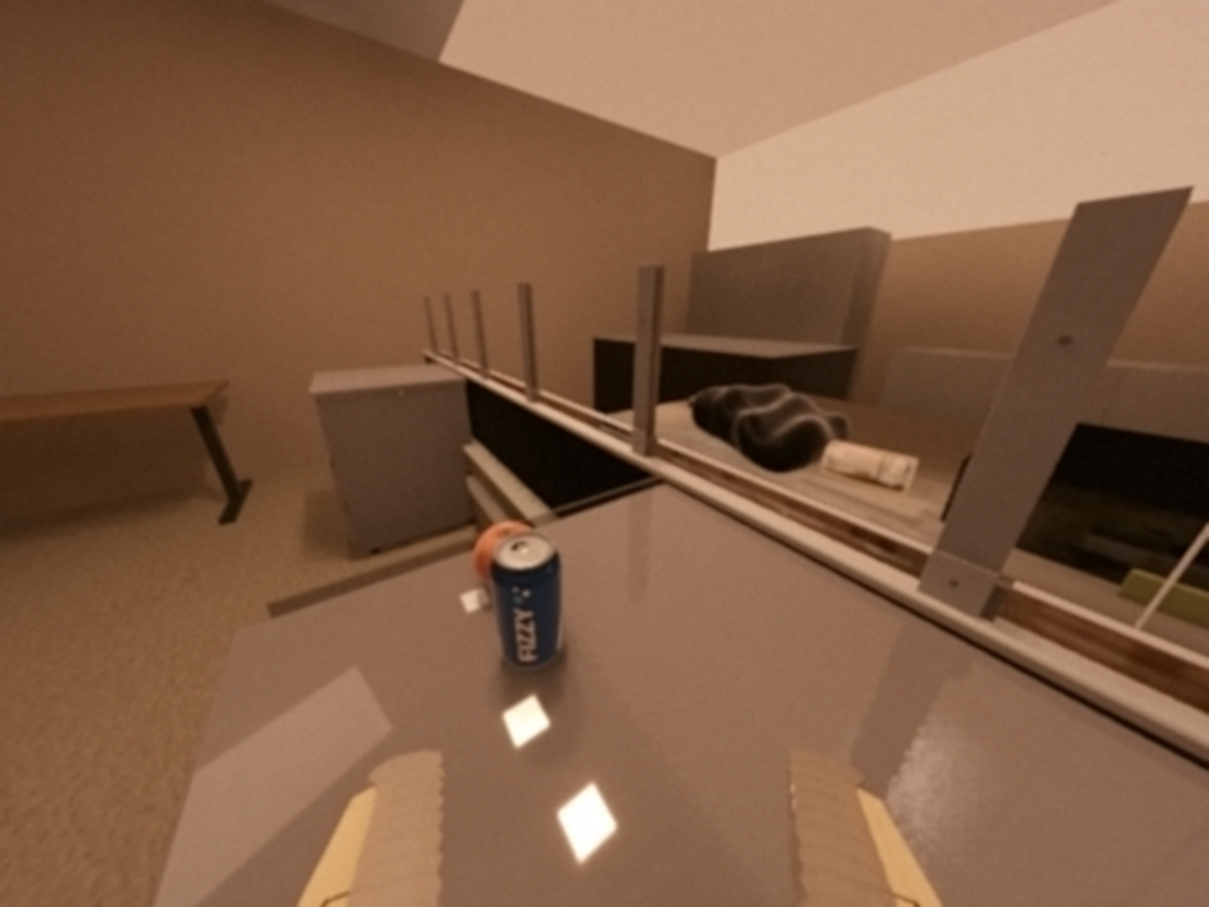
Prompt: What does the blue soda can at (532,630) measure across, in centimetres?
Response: 6.2 cm

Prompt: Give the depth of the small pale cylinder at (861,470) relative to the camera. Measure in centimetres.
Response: 65.3 cm

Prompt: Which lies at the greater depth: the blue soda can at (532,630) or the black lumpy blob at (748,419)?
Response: the black lumpy blob

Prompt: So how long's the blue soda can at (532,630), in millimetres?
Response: 127 mm

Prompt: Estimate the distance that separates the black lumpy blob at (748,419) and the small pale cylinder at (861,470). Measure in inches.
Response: 8.9 in

